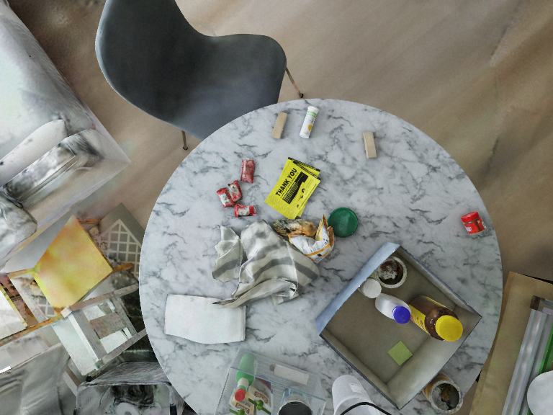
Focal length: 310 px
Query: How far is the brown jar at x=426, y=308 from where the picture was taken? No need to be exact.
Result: 30 inches
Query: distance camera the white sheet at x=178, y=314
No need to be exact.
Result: 35 inches
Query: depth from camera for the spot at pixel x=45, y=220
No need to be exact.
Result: 58 inches
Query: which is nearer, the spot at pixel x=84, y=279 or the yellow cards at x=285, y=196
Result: The yellow cards at x=285, y=196
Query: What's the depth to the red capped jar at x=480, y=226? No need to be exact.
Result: 33 inches
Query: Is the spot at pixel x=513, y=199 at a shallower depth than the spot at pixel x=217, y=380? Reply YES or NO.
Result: NO
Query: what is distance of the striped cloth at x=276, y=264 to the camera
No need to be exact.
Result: 34 inches
